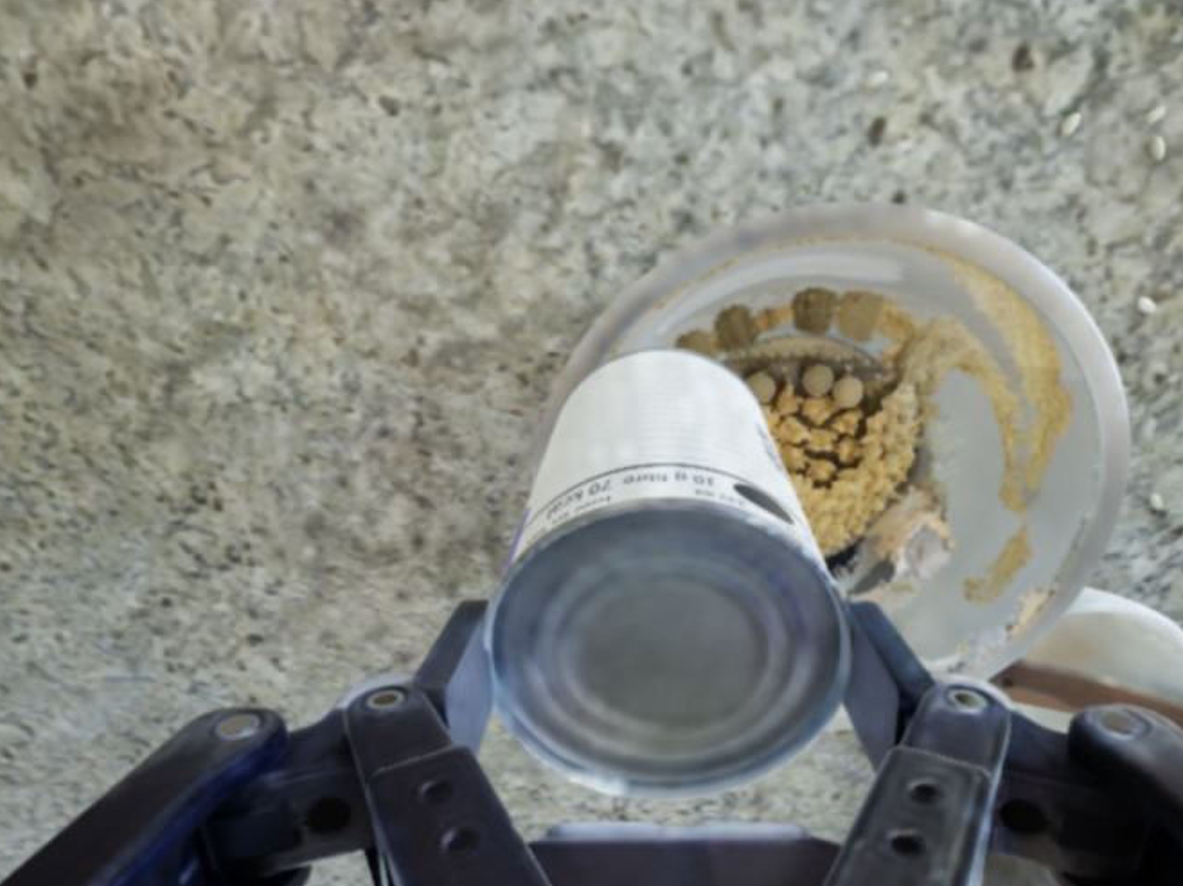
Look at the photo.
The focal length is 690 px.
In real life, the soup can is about 113 mm long.
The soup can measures 70 mm across.
